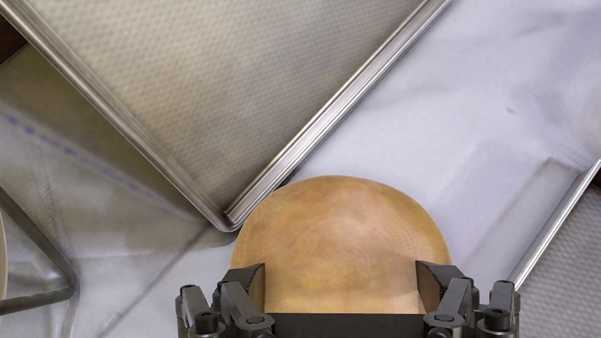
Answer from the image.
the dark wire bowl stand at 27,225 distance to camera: 9.8 inches
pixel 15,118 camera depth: 13.0 inches
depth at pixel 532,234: 10.9 inches
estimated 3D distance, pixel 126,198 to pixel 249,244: 4.4 inches
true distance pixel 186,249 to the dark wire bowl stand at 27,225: 3.5 inches
